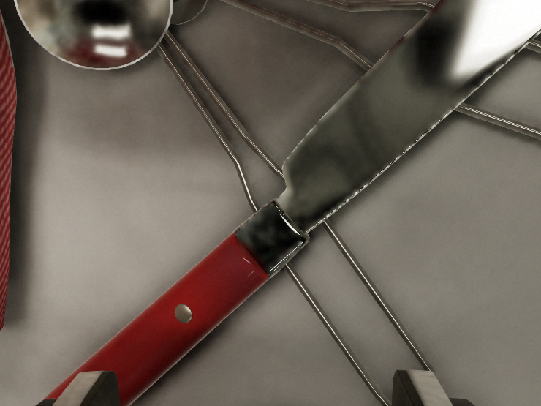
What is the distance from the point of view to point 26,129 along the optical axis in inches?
6.61

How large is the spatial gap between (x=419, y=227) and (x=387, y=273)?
0.042 feet

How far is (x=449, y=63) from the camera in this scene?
0.12 m

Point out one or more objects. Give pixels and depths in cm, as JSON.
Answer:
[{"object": "metal utensil", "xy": [66, 3], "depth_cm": 14.1}, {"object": "red handled knife", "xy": [409, 82], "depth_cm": 12.3}]

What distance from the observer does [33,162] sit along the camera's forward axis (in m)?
0.17

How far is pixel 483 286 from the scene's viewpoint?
0.426 ft

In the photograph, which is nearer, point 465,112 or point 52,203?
point 465,112

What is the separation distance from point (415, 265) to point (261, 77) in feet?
0.18

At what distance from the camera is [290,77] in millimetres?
138

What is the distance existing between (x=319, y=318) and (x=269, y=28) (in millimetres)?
67

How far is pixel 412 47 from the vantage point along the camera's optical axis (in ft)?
0.40

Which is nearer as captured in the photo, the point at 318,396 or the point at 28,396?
the point at 318,396

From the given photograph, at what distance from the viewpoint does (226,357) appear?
0.515 ft

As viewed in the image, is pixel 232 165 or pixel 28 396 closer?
pixel 232 165

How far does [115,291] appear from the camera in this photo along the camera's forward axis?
0.17 m

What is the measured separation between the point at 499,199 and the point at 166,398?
10.1 centimetres

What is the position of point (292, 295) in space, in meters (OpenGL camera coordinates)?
(0.005, -0.022, -0.147)

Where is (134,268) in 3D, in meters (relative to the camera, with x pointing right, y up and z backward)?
(-0.036, -0.017, -0.163)
